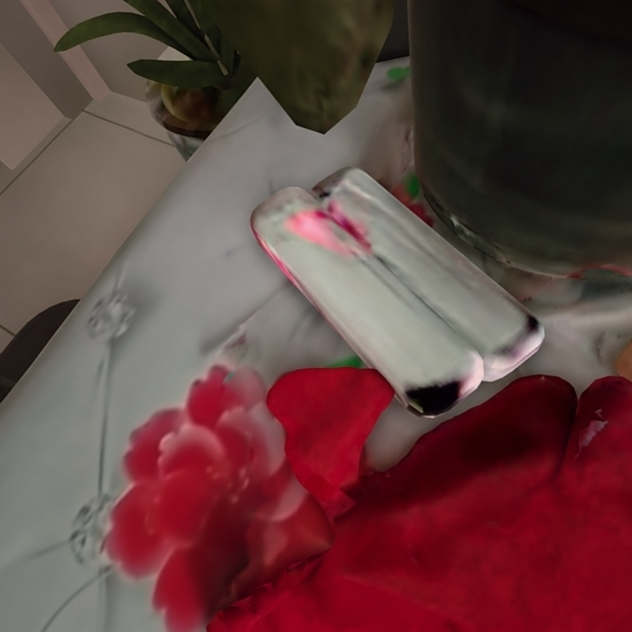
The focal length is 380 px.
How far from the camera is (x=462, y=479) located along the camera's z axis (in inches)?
6.16

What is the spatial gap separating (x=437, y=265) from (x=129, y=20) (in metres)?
0.578

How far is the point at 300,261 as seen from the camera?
0.188 metres

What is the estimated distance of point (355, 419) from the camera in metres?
0.161

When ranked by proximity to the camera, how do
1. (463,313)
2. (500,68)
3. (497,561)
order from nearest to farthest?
(500,68), (497,561), (463,313)

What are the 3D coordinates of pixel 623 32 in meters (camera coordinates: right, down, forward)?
(0.063, -0.058, 0.079)

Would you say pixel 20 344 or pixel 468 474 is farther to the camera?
pixel 20 344

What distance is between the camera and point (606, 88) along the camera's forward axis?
97 mm

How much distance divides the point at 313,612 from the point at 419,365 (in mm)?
102

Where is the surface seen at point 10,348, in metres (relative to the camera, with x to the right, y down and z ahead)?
(-0.656, 0.069, 0.821)

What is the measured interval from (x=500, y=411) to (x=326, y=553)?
9.6 centimetres

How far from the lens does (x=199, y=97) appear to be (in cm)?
60.6

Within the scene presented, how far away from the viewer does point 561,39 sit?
3.70 inches

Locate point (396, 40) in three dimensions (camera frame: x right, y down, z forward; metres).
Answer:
(0.056, -0.192, 0.266)

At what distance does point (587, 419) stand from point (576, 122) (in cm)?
10.7

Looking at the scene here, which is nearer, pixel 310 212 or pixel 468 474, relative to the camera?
pixel 468 474

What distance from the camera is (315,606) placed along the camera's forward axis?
0.145 meters

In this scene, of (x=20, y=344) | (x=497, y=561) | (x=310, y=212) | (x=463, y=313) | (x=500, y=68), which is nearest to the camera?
(x=500, y=68)

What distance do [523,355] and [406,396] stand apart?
5.2 cm

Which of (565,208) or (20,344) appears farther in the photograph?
(20,344)

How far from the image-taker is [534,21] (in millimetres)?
95

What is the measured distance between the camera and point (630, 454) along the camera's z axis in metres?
0.139

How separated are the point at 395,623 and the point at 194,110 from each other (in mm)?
666
